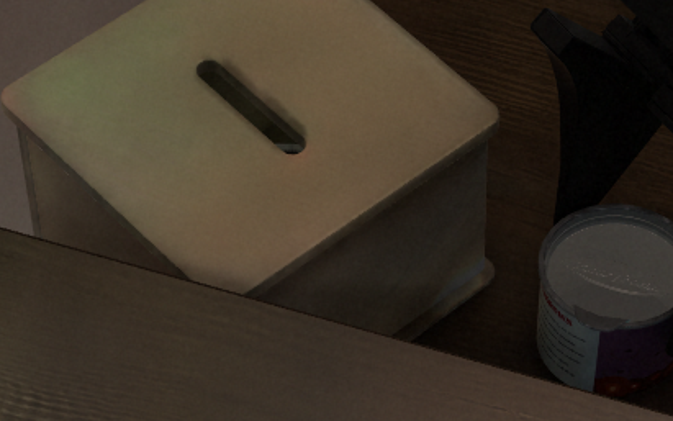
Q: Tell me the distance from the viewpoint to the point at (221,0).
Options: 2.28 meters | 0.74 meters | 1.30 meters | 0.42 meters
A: 1.30 meters
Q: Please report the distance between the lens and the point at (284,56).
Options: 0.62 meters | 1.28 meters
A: 1.28 meters
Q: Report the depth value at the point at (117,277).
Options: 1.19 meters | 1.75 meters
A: 1.19 meters
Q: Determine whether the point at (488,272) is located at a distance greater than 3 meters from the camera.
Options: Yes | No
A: No
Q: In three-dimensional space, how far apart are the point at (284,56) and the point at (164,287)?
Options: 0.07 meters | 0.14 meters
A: 0.14 meters
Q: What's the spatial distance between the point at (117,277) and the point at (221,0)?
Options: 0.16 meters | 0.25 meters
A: 0.16 meters
